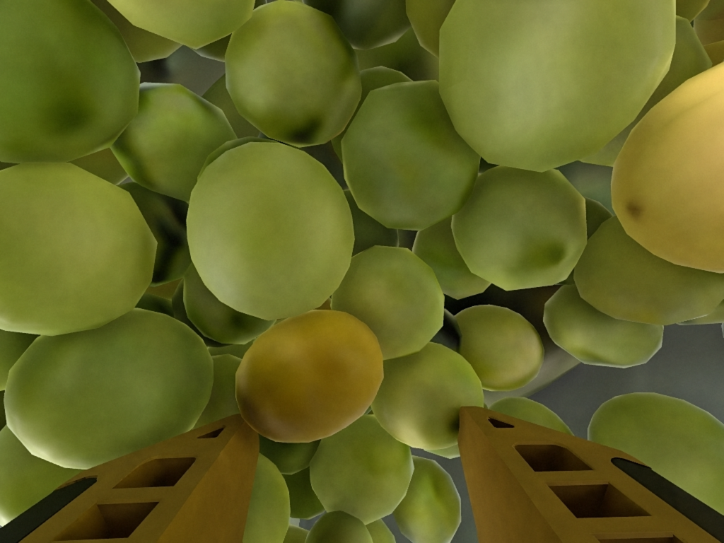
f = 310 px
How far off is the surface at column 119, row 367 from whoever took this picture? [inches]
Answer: 2.9 inches
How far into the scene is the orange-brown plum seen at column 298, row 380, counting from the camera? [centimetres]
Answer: 6.5 centimetres
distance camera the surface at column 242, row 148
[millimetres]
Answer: 62 millimetres
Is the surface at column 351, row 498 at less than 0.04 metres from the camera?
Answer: no
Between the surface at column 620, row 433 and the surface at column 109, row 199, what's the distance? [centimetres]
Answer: 15.3 centimetres
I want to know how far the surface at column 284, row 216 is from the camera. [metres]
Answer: 0.056 metres
